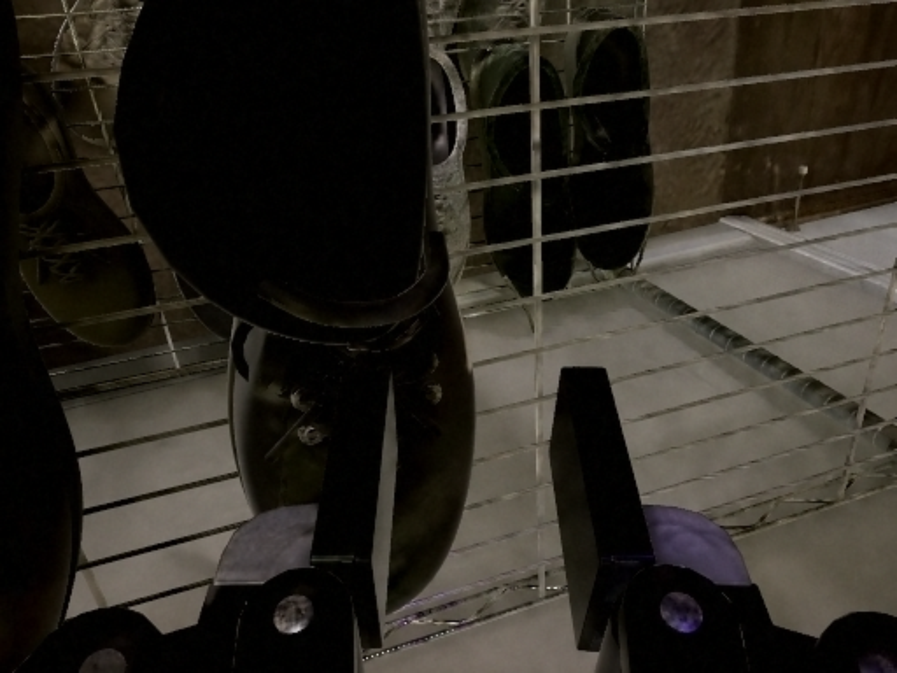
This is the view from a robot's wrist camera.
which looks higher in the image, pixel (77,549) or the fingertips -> The fingertips
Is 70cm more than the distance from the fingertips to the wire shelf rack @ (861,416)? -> Yes
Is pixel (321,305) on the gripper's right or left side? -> Left
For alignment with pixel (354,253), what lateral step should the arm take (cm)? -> 3.9cm left
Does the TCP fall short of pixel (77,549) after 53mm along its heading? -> Yes
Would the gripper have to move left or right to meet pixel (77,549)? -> Left
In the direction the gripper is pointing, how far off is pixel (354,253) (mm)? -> About 134mm
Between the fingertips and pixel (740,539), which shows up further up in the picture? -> The fingertips
